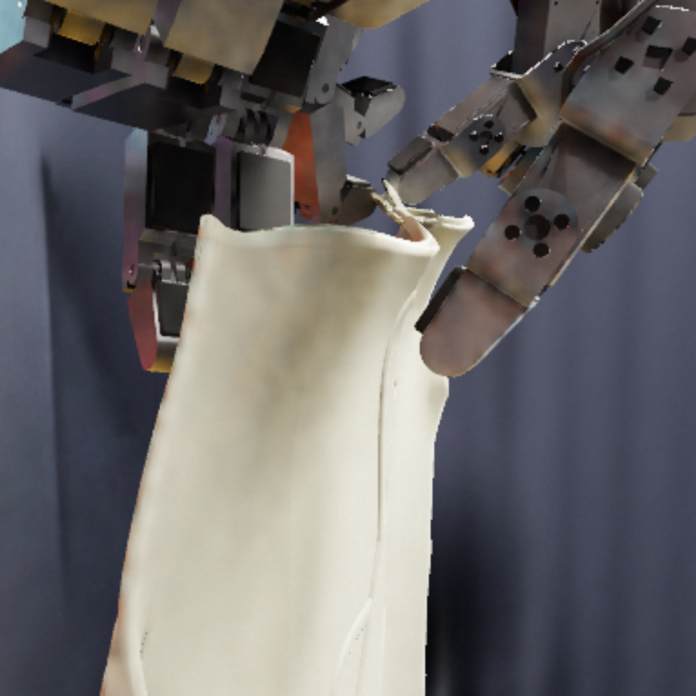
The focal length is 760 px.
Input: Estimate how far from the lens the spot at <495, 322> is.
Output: 20.3cm
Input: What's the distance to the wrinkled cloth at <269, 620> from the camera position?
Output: 19.8cm
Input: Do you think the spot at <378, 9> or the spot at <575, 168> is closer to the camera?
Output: The spot at <575, 168>
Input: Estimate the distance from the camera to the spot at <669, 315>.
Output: 157.2cm
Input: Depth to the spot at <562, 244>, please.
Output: 19.2cm
